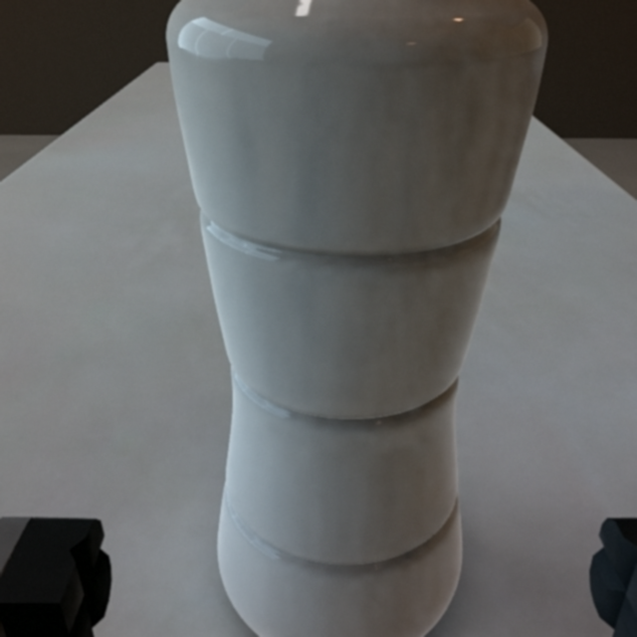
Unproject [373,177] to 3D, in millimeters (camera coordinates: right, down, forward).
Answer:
(8, -21, 102)

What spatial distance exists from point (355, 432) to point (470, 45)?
0.07 meters

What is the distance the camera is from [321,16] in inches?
3.69

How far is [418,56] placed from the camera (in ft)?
0.31

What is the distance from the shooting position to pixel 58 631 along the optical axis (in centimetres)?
9.1

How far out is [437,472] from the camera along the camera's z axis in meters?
0.15

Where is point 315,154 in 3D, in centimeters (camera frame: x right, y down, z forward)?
(-0.1, -2.4, 10.1)

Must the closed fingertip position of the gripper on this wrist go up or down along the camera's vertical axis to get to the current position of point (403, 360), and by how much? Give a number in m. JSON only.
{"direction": "up", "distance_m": 0.028}

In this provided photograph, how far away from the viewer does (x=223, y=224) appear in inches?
4.67

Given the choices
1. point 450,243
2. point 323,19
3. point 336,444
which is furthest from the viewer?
point 336,444

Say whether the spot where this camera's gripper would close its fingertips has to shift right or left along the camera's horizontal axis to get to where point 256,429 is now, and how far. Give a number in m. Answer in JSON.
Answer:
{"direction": "left", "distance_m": 0.018}

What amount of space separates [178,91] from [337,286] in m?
0.04

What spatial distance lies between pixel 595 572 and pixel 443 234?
59 mm

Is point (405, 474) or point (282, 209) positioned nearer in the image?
point (282, 209)

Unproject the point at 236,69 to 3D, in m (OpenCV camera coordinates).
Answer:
(-0.012, -0.036, 0.099)

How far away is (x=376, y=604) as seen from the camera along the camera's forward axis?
152 mm

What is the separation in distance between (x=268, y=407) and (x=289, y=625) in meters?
0.06

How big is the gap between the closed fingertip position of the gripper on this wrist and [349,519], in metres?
0.04

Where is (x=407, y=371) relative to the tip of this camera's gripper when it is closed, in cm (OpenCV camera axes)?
(1.1, -2.6, 1.8)

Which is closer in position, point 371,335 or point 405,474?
point 371,335

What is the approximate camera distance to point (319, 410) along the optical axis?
131 millimetres

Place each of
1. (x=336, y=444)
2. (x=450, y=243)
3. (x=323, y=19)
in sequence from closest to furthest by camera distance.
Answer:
(x=323, y=19), (x=450, y=243), (x=336, y=444)

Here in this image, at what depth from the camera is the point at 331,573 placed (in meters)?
0.15

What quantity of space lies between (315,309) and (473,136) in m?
0.04

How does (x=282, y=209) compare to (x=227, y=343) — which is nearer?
(x=282, y=209)

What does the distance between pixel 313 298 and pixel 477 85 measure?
42 mm

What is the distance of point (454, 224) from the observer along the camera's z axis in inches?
4.40
